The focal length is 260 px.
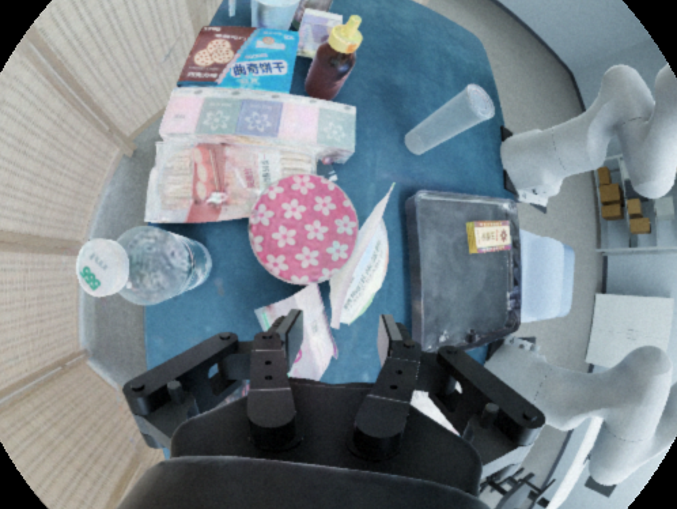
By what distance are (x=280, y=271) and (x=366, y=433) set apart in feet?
0.38

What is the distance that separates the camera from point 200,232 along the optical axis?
319mm

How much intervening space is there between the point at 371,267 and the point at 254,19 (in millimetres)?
422

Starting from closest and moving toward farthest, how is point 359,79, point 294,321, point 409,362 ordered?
point 409,362 → point 294,321 → point 359,79

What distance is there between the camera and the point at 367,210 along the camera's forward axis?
1.295 ft

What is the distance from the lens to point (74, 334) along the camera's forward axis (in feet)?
2.25

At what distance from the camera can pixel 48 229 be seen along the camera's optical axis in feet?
1.66

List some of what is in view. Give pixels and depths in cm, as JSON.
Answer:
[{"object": "clear cup", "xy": [454, 117], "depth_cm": 29.8}, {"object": "blue brown food box", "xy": [214, 64], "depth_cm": 27.7}]

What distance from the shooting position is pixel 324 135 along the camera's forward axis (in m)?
0.33

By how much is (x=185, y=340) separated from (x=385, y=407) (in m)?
0.34

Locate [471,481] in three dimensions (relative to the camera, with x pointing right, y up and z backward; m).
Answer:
(0.030, -0.051, -0.039)

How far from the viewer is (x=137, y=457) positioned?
53.6 cm

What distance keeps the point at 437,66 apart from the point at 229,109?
465 mm

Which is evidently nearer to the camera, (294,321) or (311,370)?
(294,321)

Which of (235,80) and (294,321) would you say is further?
(235,80)

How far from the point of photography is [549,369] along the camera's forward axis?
0.35m

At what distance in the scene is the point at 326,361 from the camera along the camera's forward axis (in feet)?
1.03

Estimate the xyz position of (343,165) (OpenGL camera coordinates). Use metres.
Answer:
(0.007, 0.134, -0.384)
